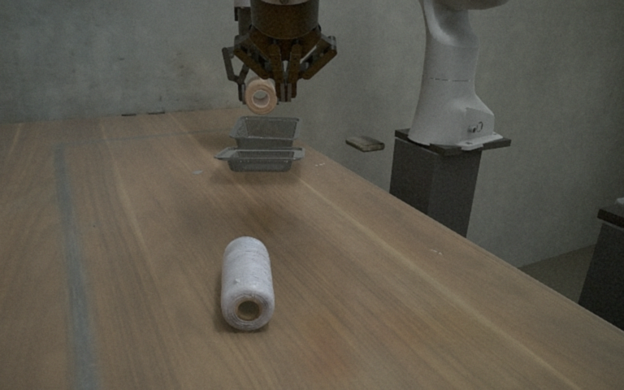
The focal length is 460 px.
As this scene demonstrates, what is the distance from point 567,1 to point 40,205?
1.942 meters

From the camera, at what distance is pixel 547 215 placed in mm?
2199

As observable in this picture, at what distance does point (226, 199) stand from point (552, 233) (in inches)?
81.35

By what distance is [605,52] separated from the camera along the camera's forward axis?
1986 mm

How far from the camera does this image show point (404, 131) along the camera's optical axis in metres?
1.086

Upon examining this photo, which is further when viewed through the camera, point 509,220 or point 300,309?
point 509,220

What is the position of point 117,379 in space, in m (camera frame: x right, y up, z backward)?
(-0.156, -0.148, -0.365)

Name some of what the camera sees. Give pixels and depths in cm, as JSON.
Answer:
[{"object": "white string roll", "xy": [241, 256], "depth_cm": 44.9}, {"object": "tan hollow cylinder", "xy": [266, 106], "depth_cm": 83.8}, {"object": "gray clamshell container", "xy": [266, 153], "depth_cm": 87.1}]

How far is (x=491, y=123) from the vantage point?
3.435 feet

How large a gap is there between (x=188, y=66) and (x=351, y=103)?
53.6cm

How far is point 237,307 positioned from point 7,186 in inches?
21.04

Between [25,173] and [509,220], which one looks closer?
[25,173]

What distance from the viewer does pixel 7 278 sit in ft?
1.607

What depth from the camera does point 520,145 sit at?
1939mm

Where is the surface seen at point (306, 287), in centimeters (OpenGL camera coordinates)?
(-0.6, -10.0, -49.4)

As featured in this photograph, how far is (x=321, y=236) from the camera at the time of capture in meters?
0.603

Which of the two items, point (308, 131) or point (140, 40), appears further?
point (308, 131)

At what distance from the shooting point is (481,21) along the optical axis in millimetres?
1620
